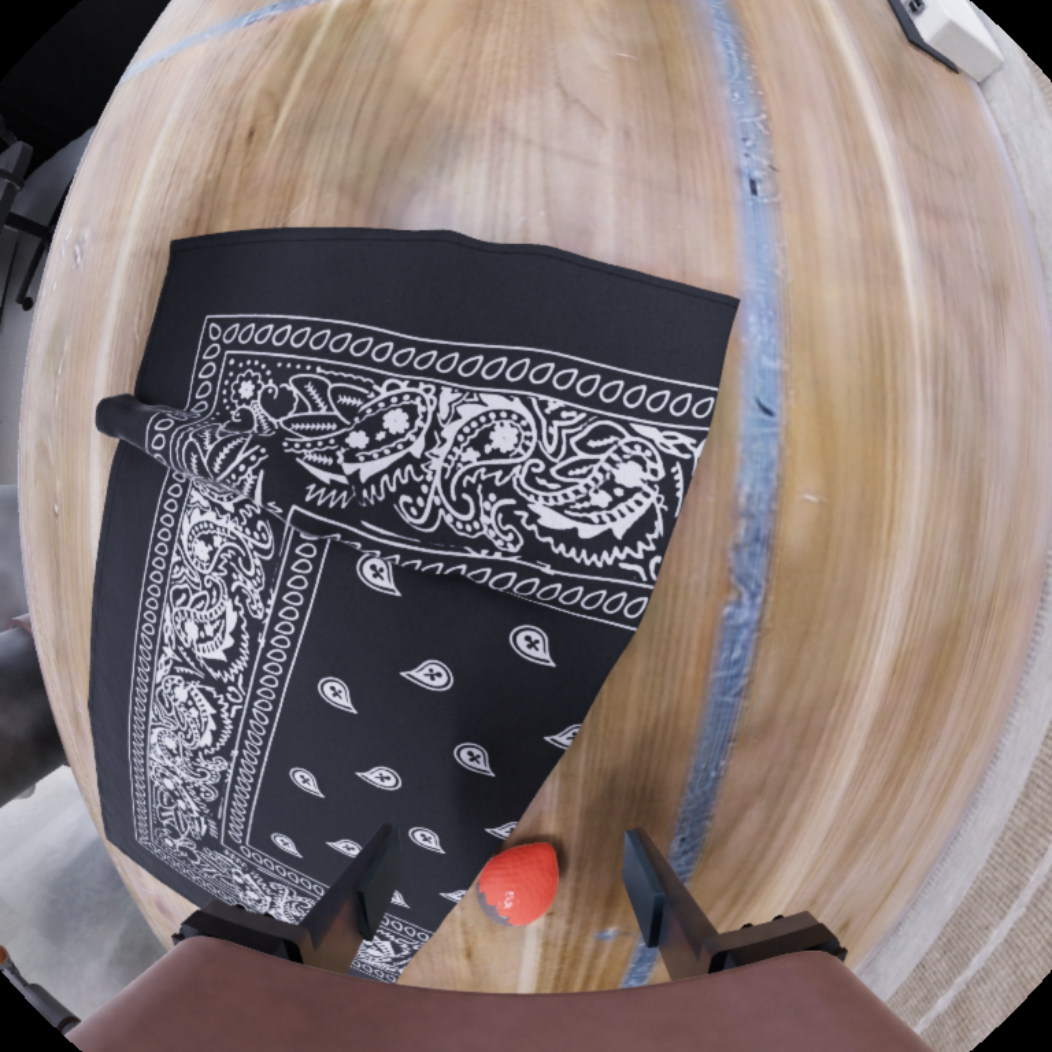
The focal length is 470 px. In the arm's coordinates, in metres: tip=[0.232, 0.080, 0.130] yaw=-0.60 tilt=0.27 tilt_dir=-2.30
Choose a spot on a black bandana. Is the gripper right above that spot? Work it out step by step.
Black bandana: at (312, 677)
Going straight down, the gripper lands at: (520, 758)
Offset right in the image ≈ -0.099 m
Offset up in the image ≈ 0.037 m
Image right, in the arm's axes = (cos(yaw), sin(yaw)) = (cos(-0.60), sin(-0.60)) = (0.825, -0.565)
Image up, in the arm's axes = (-sin(yaw), cos(yaw)) = (0.565, 0.825)
Move = offset right × image right + offset up × image up = -0.099 × (0.825, -0.565) + 0.037 × (0.565, 0.825) = (-0.061, 0.086) m
Goal = tip + move = (0.232, 0.080) + (-0.061, 0.086) = (0.171, 0.166) m
Length of the move = √((-0.061)² + 0.086²) = 0.105 m
Lined up (within 0.02 m)? 0.105 ≥ 0.02, so no
